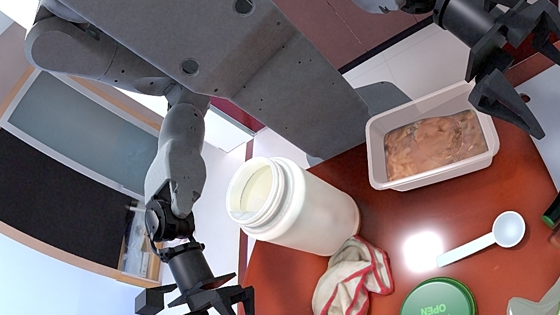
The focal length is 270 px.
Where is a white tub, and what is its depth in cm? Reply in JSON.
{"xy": [274, 214], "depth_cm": 32.2}
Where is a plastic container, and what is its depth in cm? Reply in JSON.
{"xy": [449, 102], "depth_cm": 36.8}
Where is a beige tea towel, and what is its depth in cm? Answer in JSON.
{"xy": [335, 295], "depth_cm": 37.4}
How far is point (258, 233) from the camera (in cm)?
33.6
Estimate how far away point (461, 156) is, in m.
0.34
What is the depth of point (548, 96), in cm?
28.1
